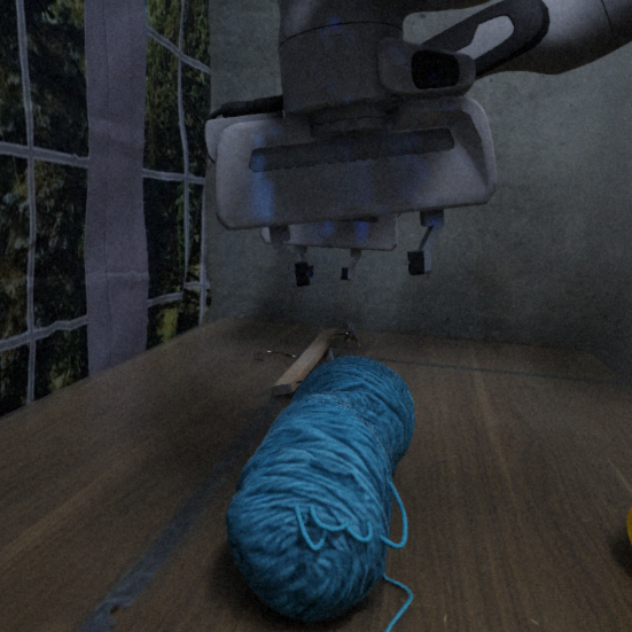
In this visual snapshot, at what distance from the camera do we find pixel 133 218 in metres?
0.856

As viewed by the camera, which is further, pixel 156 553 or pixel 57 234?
pixel 57 234

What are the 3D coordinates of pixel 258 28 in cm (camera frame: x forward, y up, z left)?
(112.3, 55.8, 11.2)

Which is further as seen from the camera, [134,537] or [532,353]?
[532,353]

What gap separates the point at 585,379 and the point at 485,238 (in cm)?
33.1

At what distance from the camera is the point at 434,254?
112.1 cm

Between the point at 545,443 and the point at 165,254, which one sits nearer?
the point at 545,443

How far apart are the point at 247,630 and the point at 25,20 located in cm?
61.6

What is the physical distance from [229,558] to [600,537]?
0.281 m

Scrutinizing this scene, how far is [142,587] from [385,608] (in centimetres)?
15.0

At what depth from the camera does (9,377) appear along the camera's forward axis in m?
0.615

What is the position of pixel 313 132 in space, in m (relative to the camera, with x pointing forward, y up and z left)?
(0.401, 0.127, 0.002)

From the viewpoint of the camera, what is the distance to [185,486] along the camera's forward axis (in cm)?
48.1

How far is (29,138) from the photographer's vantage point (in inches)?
23.80

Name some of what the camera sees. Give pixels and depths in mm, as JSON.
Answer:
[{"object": "loose yarn", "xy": [398, 615], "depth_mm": 336}, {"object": "wooden clip hanger", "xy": [283, 388], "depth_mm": 724}, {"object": "teal yarn", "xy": [309, 465], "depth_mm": 317}]

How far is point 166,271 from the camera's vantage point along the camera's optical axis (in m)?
0.956

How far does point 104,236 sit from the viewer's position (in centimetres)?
78.8

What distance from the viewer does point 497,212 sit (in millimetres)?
1086
